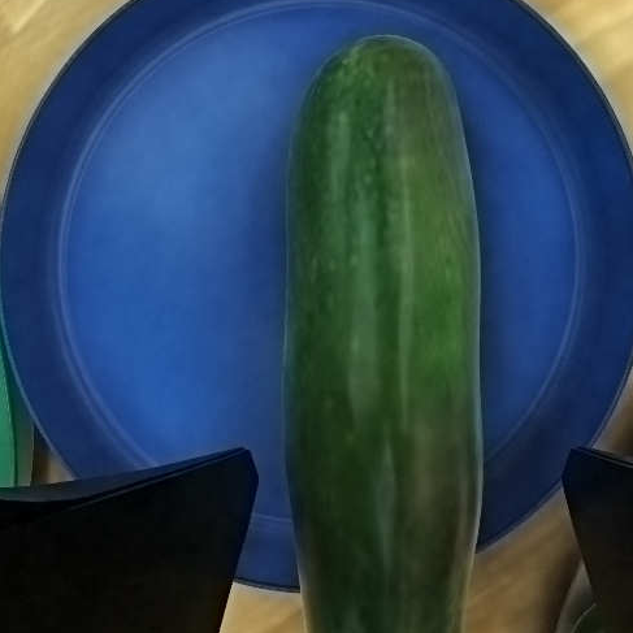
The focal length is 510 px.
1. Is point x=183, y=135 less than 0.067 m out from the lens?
no
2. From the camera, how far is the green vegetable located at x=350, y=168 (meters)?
0.099 m
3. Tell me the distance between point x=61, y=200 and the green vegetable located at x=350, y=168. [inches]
4.1 in
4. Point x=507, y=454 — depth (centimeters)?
13.7 cm
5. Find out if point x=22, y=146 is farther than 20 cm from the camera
no
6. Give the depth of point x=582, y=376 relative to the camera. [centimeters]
12.8 cm
